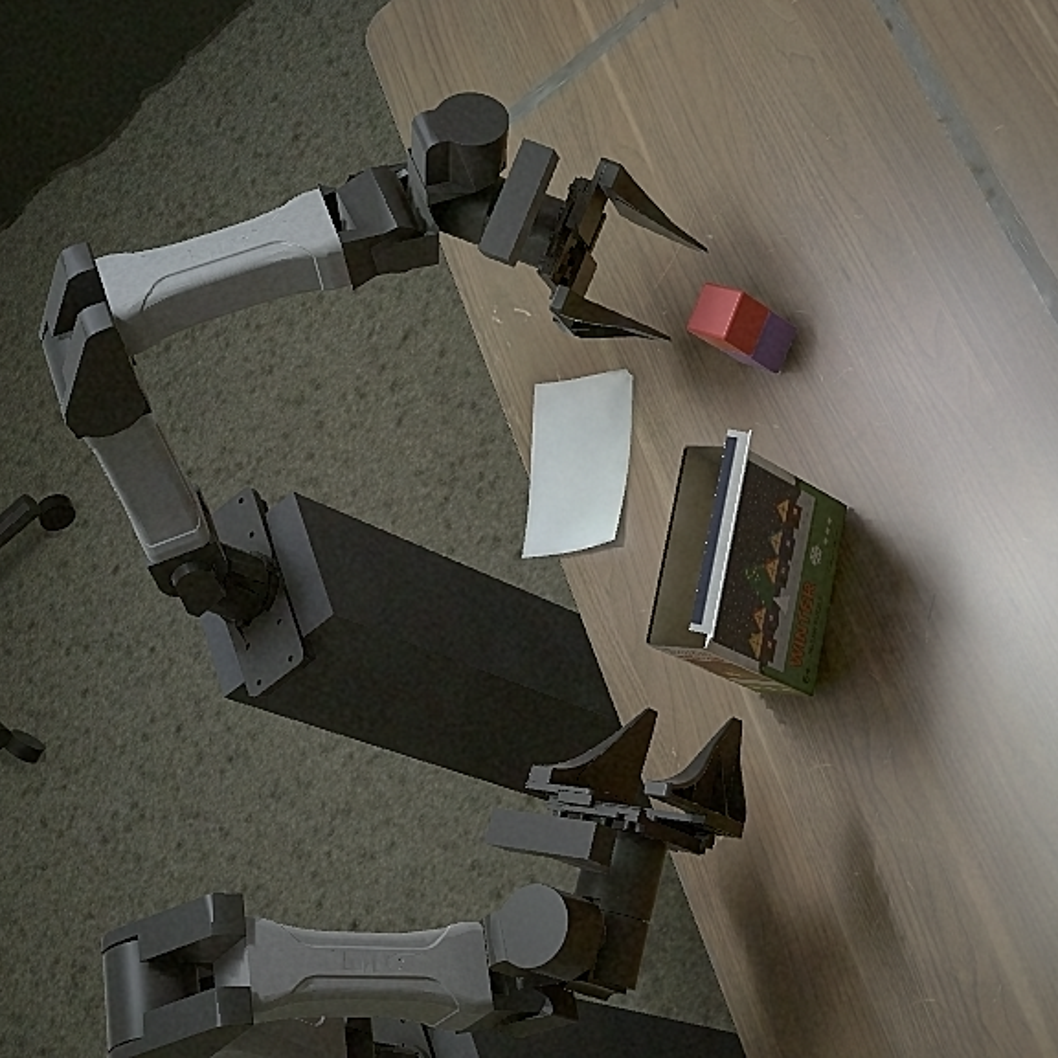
depth at the red block seen at [722, 307] - 1.92 metres.
the purple block seen at [772, 344] depth - 1.96 metres.
sensor-to-white paper seen at [583, 485] distance - 2.06 metres.
